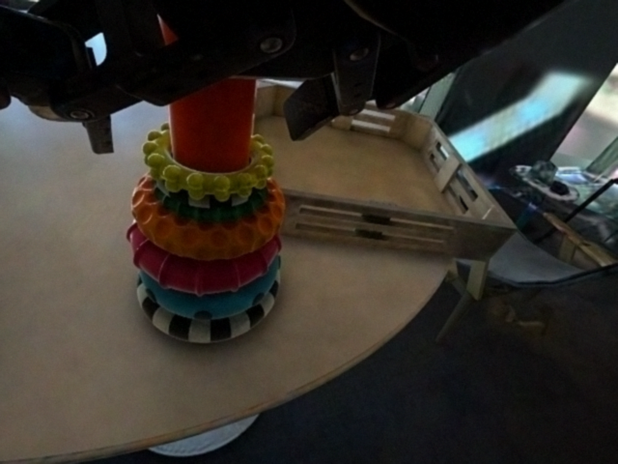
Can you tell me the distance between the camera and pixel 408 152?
0.502 meters

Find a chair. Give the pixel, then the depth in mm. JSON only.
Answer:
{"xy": [546, 270], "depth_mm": 1355}

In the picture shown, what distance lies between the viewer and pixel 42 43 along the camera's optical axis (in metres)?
0.072

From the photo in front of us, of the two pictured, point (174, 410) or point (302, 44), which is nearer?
point (302, 44)

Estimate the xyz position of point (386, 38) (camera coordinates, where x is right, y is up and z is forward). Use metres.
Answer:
(0.022, 0.056, 0.085)

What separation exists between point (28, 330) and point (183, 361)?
0.101 meters

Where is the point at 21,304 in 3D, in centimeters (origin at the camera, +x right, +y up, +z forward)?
(-19.6, -4.9, 20.3)

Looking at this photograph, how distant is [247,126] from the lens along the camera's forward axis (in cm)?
14.4

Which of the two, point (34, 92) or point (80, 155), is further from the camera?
point (80, 155)

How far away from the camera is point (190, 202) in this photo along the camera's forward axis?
0.147 m

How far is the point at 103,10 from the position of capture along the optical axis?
6.8cm

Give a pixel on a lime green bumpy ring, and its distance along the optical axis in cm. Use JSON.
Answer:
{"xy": [219, 183], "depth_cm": 13.8}

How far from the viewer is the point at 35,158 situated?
30.6cm

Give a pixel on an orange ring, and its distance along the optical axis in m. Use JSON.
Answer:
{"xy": [266, 217], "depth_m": 0.171}

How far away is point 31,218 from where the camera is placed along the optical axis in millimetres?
253

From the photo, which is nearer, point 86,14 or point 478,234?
point 86,14

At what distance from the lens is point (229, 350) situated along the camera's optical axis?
0.211 meters

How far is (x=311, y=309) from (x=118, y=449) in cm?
14.7

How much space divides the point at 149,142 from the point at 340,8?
0.115 m

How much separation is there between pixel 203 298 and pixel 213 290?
0.016m
